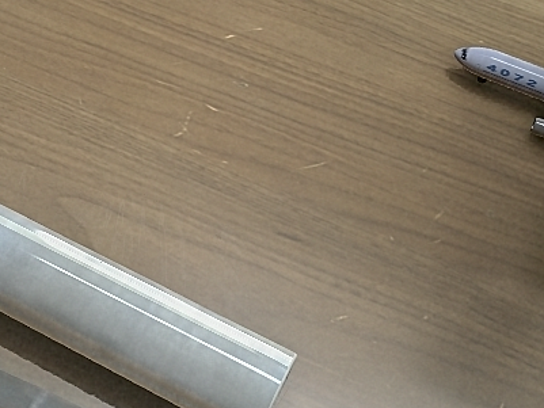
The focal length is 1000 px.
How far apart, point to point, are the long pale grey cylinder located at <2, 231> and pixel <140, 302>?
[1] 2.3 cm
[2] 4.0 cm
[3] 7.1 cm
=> 3
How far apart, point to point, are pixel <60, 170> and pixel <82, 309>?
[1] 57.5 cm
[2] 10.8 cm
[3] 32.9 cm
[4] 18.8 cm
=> 2
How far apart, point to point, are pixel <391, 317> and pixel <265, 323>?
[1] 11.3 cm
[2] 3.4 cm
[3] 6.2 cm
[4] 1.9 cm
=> 3
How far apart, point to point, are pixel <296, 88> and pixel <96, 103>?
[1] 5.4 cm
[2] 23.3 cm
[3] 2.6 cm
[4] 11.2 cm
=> 4
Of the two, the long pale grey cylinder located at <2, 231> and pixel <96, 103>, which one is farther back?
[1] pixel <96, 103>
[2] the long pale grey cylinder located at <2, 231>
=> 1
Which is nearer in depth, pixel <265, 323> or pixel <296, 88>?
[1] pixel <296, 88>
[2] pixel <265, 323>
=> 2
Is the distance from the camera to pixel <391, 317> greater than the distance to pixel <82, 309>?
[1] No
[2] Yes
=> 2
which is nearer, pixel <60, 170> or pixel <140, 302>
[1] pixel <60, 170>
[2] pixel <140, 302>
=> 2
